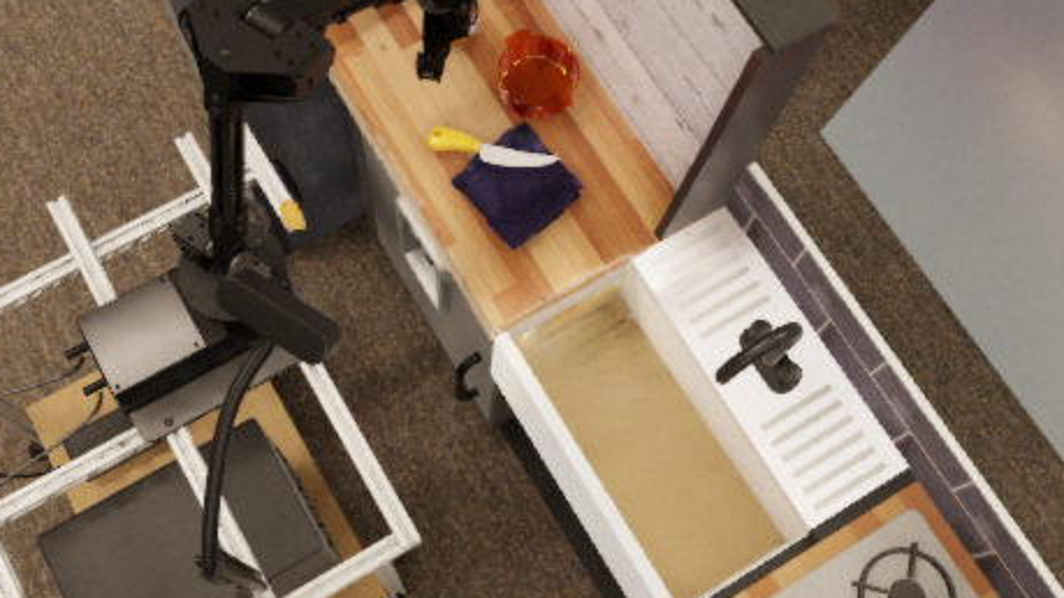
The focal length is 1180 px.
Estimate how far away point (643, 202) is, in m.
1.23
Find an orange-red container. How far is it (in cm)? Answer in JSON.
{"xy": [532, 70], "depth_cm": 127.3}
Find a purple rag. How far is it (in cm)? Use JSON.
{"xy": [520, 191], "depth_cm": 122.0}
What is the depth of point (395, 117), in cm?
125.3
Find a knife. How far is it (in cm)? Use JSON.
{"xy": [462, 140], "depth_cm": 123.0}
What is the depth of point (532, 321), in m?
1.22
